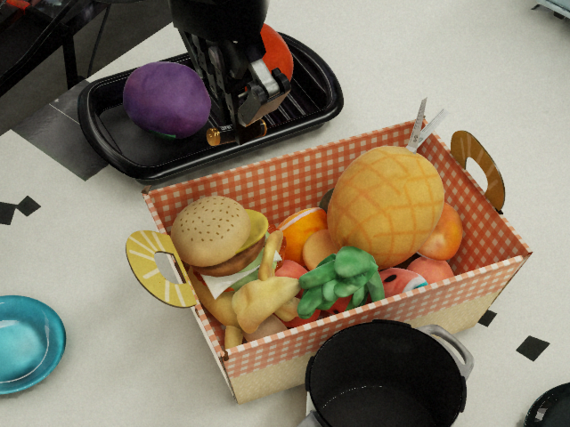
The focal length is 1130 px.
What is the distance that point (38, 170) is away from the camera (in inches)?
42.31

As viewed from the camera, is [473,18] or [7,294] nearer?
[7,294]

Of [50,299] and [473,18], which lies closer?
[50,299]

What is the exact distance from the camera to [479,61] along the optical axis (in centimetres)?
121.2

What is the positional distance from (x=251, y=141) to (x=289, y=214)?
11.0 cm

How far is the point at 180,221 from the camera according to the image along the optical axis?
91.4cm

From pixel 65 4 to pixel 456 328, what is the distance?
24.11 inches

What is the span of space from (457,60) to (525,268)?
0.966ft

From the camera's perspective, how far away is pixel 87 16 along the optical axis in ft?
4.248

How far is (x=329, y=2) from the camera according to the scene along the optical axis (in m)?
1.275

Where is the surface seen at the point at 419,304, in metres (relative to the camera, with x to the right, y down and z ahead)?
(0.104, 0.071, 0.875)

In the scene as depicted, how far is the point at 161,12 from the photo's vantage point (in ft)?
8.228

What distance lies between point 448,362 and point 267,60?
379 millimetres

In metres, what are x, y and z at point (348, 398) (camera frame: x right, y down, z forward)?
(0.051, 0.148, 0.902)

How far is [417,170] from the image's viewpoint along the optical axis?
0.893m

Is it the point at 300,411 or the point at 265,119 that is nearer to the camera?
the point at 300,411

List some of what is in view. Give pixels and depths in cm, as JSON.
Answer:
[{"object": "pineapple toy", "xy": [370, 191], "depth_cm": 88.2}, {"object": "purple plush vegetable", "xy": [158, 92], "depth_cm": 106.0}, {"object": "toy hamburger", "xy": [207, 243], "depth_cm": 89.4}]

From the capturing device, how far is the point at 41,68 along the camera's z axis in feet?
7.752
